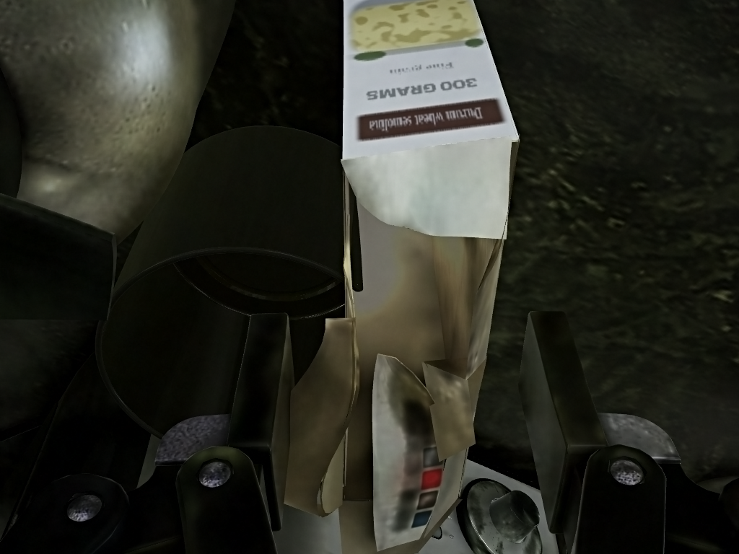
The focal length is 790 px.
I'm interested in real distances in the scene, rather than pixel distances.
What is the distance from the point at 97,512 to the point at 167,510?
0.011 m

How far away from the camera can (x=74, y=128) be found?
0.552 feet

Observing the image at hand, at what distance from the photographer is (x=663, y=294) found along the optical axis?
14.17 inches

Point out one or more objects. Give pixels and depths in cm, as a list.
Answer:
- food package (411, 55): 15.1 cm

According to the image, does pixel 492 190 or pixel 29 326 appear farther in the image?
pixel 29 326

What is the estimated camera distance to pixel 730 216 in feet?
1.089

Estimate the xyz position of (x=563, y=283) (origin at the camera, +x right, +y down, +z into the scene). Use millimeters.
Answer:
(88, 3, 356)

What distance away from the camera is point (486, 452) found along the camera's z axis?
0.435 metres

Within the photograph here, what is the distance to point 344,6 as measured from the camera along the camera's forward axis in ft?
0.571

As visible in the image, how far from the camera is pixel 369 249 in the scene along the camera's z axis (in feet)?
0.857

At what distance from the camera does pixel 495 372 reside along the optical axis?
0.393 metres

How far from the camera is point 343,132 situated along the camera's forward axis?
0.132 m

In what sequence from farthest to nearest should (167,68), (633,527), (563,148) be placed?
(563,148) → (167,68) → (633,527)

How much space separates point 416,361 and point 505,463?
0.244m

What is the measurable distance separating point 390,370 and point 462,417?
0.052ft

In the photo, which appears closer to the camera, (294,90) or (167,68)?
(167,68)

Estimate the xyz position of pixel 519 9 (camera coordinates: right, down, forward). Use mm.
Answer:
(53, -94, 275)

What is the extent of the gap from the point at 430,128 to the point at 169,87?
3.14 inches
